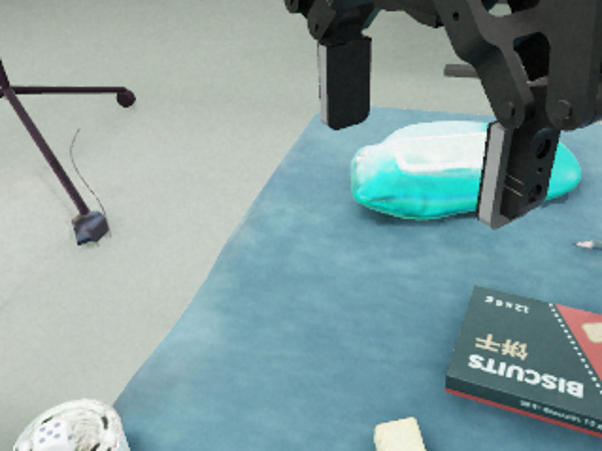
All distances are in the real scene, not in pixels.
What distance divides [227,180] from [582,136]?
1.521 m

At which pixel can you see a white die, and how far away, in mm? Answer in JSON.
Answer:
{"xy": [50, 436], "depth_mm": 347}

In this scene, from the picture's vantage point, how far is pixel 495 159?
186mm

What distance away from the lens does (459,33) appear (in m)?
0.173

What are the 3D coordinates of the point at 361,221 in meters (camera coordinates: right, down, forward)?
(0.058, -0.004, 0.584)

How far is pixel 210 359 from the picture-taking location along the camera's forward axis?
0.455 meters

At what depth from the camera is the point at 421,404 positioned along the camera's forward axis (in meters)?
0.405

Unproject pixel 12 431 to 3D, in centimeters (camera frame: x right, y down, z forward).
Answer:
(-59.4, 42.4, 131.6)

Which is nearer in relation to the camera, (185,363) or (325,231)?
(185,363)

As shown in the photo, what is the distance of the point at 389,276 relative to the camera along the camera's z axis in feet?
1.689

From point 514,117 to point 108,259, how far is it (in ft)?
5.648

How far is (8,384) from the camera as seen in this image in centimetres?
142.4

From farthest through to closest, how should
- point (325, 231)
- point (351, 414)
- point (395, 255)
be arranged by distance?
point (325, 231), point (395, 255), point (351, 414)

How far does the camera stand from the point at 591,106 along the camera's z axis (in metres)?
0.153

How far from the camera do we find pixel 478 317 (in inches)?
17.40

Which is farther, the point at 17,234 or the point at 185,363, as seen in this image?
the point at 17,234

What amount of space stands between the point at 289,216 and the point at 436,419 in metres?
0.265

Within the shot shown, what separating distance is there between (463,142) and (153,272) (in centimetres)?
125.5
